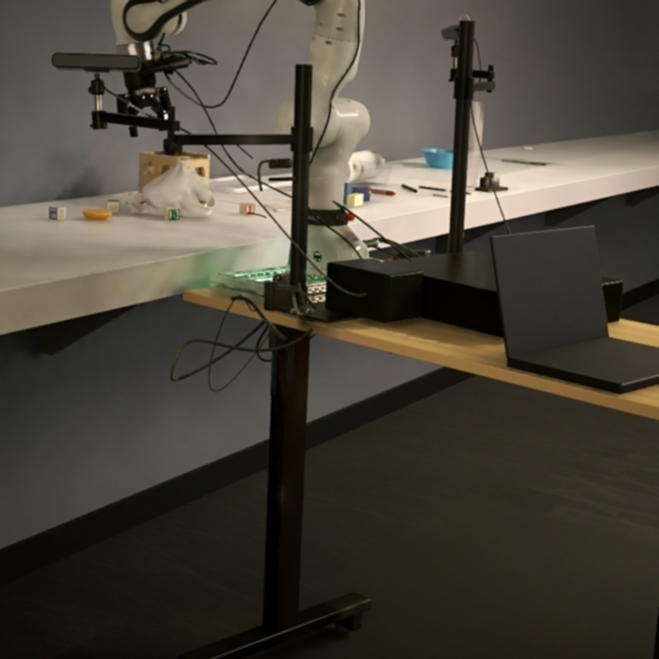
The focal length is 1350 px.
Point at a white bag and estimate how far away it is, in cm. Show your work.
Location: (164, 191)
Opposite edges: (148, 214), (206, 181)
Span in pixels = sqrt((206 - 148)^2 + (214 - 181)^2) = 67 px
Real span: about 18.4 cm
Distance = focal length * real span / span in pixels = 1350 * 18.4 / 67 = 370.7 cm
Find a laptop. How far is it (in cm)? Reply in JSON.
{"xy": [557, 285], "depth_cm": 251.6}
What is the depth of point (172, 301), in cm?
425.7
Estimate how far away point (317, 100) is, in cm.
297.1
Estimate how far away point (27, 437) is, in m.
3.784
